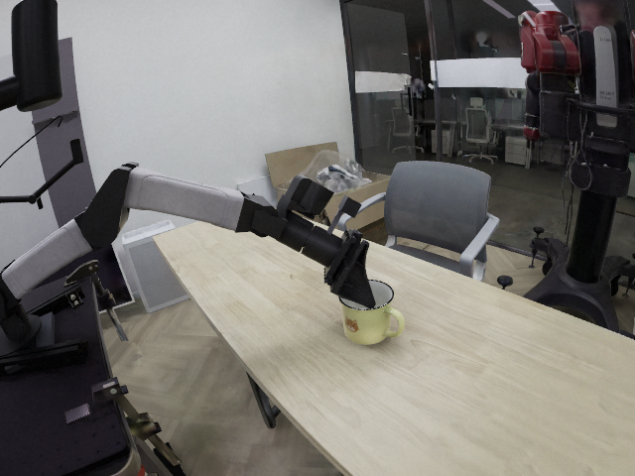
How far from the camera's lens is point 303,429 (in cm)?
40.8

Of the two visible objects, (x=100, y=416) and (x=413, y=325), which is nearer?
(x=100, y=416)

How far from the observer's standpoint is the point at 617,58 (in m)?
0.755

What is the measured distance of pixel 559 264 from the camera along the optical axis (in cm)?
145.0

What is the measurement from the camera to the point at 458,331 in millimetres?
544

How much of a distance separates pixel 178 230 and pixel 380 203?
1532mm

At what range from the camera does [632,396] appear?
0.297 metres

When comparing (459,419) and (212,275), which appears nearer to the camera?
(459,419)

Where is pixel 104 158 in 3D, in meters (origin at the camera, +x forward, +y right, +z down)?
(1.764, -1.382, -0.519)

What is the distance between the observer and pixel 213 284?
31.92 inches

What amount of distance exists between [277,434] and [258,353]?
2.470 feet

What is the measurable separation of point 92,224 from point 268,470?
1.003 metres

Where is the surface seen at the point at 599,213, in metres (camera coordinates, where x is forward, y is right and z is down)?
(1.069, 1.259, -0.108)

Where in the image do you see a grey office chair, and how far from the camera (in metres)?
[431,191], 1.272 metres

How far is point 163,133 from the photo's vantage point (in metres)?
1.978

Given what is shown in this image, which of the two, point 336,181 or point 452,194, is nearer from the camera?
point 452,194

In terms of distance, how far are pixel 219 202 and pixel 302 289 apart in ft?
1.122

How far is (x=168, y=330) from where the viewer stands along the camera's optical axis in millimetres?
1746
